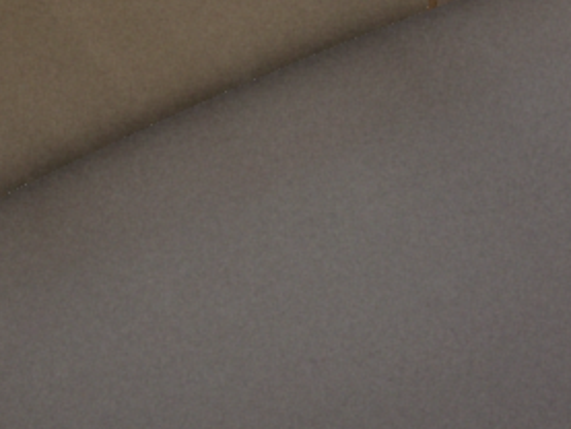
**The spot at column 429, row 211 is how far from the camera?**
The estimated depth of the spot at column 429, row 211 from the camera is 134 mm.

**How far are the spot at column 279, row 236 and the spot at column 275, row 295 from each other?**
The straight-line distance between the spot at column 279, row 236 and the spot at column 275, row 295 is 18 mm.

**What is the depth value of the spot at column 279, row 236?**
The depth of the spot at column 279, row 236 is 136 mm.

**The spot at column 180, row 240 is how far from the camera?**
Along the camera's viewing axis, the spot at column 180, row 240 is 139 mm out.

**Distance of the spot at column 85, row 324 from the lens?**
Looking through the camera, the spot at column 85, row 324 is about 134 mm away.

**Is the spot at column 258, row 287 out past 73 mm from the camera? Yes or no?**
yes

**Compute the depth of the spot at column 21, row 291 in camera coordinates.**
The range from the camera to the spot at column 21, row 291 is 139 mm.

